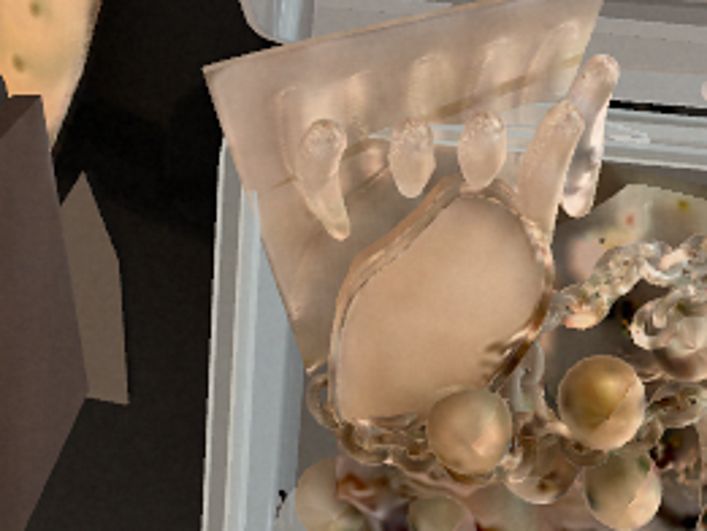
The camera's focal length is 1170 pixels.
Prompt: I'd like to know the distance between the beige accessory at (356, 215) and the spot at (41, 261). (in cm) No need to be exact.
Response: It's about 5 centimetres.

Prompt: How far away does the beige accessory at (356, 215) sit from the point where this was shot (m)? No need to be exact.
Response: The camera is 0.13 metres from the beige accessory at (356, 215).

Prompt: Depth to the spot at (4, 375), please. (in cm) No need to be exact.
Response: I'd estimate 8 centimetres.

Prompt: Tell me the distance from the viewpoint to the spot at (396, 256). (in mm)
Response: It's about 123 millimetres away.

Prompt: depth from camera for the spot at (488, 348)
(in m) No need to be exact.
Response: Maybe 0.13 metres.

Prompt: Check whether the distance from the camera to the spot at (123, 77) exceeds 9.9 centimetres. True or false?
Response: true

